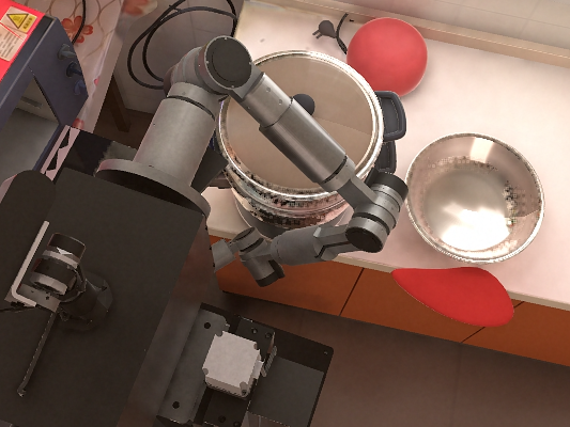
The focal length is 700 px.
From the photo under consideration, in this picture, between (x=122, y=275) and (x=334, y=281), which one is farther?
(x=334, y=281)

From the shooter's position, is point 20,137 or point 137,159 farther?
point 20,137

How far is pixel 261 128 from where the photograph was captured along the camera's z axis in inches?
38.84

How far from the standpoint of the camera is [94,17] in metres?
1.688

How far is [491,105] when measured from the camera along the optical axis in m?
1.609

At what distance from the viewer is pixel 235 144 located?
1.202m

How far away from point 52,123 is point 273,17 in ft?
1.852

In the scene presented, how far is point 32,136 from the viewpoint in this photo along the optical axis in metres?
1.492

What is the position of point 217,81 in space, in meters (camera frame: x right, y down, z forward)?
(-0.089, -0.174, 0.927)

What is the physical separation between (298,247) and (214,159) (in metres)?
0.215

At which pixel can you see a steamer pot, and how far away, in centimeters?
[271, 216], 130.5 centimeters

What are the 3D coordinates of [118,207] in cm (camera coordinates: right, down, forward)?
(-19.6, -0.7, 83.1)

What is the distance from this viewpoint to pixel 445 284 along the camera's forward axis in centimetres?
143.2

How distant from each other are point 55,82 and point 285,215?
1.786 ft

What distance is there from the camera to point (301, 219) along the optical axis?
1296 mm

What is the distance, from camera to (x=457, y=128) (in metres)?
1.584

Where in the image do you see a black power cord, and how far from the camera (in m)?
[154, 25], 1.581 m

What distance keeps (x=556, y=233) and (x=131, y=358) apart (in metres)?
1.058

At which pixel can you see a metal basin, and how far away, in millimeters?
(483,175), 1536 millimeters
